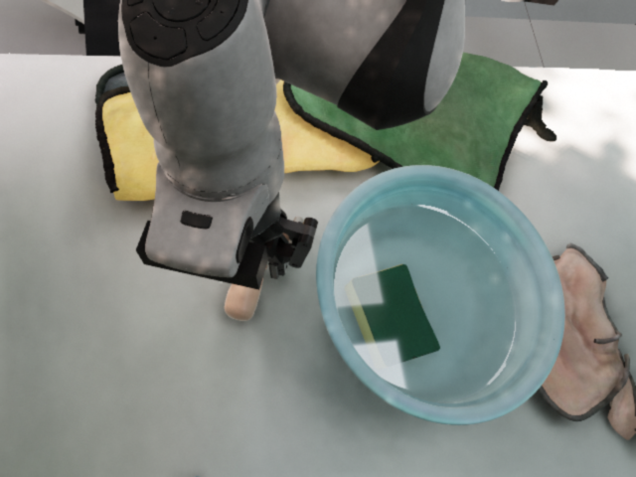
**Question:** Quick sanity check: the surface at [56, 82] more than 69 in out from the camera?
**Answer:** Nope.

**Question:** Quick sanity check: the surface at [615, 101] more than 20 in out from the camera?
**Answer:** Yep.

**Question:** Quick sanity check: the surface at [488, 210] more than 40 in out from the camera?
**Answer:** Nope.

